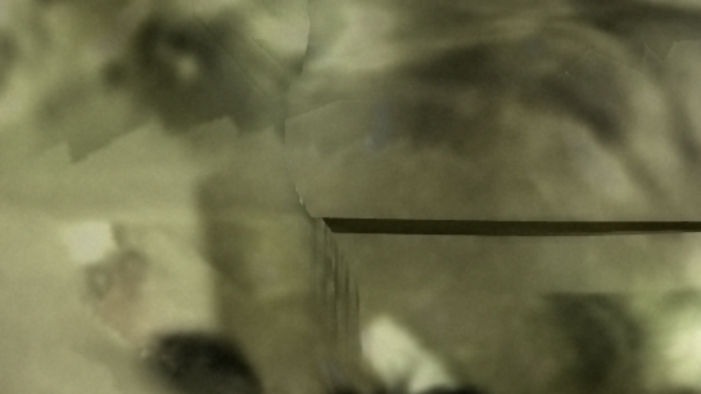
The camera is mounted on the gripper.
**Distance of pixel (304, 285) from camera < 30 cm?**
Yes.

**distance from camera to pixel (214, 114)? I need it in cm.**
11.9

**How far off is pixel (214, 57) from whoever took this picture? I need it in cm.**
11.8

